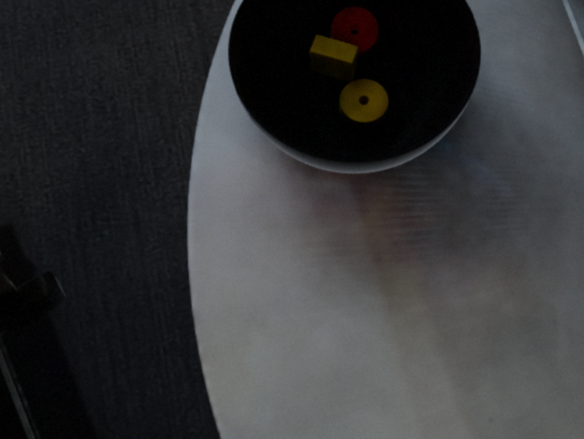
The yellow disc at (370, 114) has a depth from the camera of 0.755 m.
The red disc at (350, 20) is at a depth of 0.777 m.
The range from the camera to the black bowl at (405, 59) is 0.787 m.
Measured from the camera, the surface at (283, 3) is 0.773 m away.
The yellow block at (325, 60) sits 0.763 m from the camera.
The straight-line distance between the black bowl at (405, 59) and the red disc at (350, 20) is 0.050 m.
